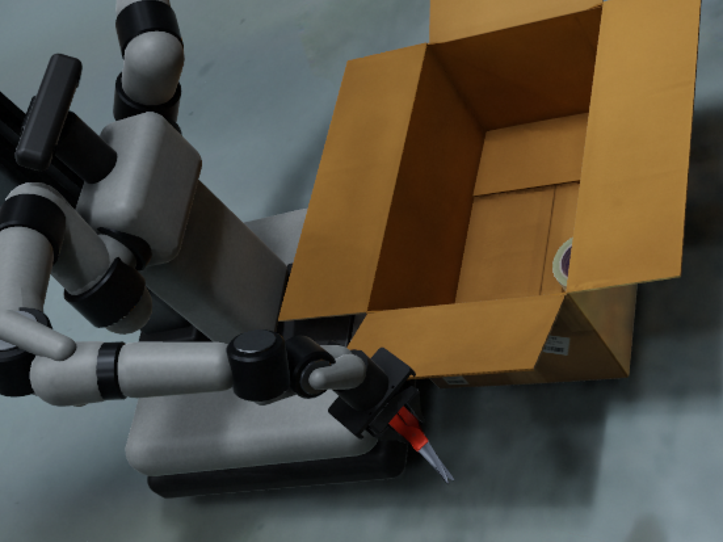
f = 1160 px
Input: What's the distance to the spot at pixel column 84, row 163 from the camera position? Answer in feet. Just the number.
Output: 5.1
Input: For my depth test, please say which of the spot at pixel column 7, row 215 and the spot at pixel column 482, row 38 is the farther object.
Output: spot at pixel column 482, row 38
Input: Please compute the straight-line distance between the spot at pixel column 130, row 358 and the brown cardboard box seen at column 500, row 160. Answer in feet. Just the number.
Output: 3.4
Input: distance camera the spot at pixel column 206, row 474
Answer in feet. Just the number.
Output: 6.3
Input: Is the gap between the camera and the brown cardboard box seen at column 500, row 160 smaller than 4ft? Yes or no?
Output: No
